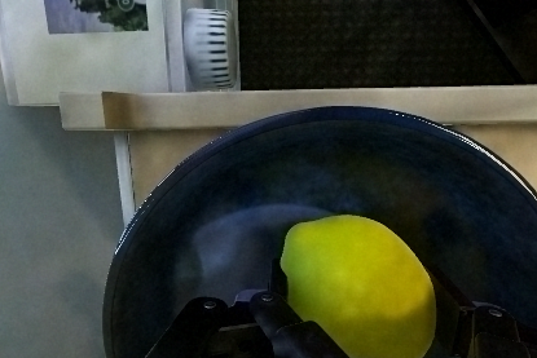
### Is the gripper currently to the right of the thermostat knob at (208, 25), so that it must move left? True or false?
true

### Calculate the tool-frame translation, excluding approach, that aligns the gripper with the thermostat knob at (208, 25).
0.10 m left and 0.14 m up

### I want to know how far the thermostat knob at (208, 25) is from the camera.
approximately 0.26 m

